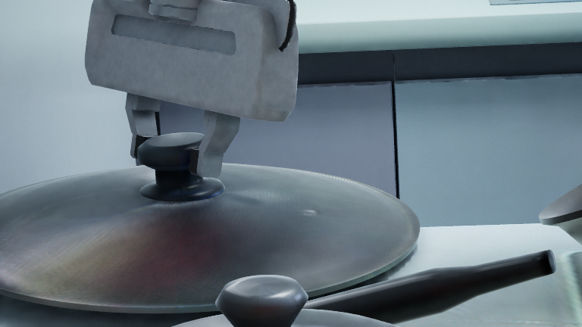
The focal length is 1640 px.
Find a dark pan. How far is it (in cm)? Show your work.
Pixel: (443, 287)
Opposite edges: (425, 270), (436, 314)
Apparent size = √((436 - 425)² + (314 - 270)²) = 45 px
True size ≈ 2.5 cm
Depth = focal length · true size / apparent size = 1640 · 2.5 / 45 = 91.1 cm
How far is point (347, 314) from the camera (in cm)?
77.5
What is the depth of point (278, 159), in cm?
216.0
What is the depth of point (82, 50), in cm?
180.1
